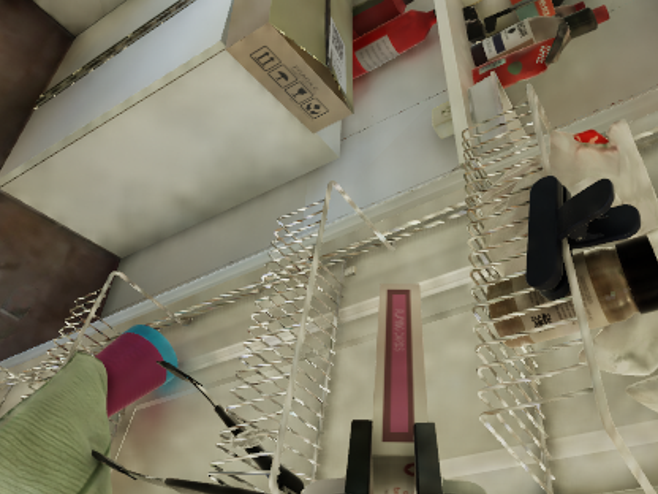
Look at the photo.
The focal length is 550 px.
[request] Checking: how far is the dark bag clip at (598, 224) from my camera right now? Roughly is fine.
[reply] ~31 cm
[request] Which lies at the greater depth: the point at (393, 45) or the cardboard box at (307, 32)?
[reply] the point at (393, 45)
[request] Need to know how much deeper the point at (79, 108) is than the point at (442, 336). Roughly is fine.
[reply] ~93 cm
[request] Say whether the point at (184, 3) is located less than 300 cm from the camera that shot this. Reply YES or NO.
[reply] YES
